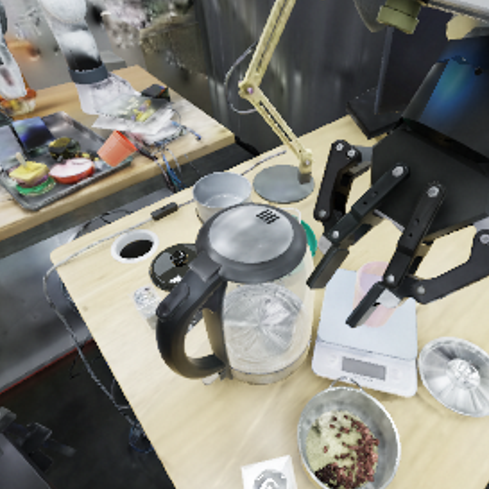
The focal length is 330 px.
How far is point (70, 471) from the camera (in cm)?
108.8
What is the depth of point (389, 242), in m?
0.68
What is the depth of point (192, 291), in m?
0.33
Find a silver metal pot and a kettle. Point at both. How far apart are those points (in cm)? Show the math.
Silver metal pot: at (328, 400), depth ≈ 45.6 cm
Kettle: at (237, 287), depth ≈ 34.0 cm
Difference across the image ≈ 19.9 cm
Depth difference = 45.6 − 34.0 = 11.6 cm
Straight-line distance = √(difference across the image² + depth difference²) = √(19.9² + 11.6²) = 23.0 cm
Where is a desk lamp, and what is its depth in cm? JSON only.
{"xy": [285, 190], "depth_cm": 77.6}
